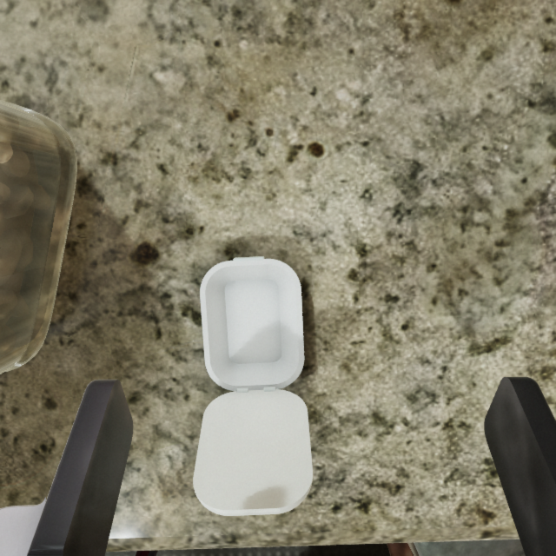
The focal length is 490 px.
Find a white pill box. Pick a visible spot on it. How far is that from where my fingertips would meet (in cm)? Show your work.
Where the fingertips would meet: at (309, 360), depth ≈ 12.5 cm
White pill box: at (258, 432), depth ≈ 20.4 cm
Ahead = object depth - fingertip depth = 20.4 - 12.5 = 7.9 cm
Right of the fingertips ≈ -1.6 cm
Down from the fingertips ≈ 4.3 cm
Straight-line distance = √(ahead² + right² + down²) = √(7.9² + (-1.6)² + 4.3²) = 9.1 cm
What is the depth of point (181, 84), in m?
0.218
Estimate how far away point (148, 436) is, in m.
0.242
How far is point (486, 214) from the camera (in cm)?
22.5
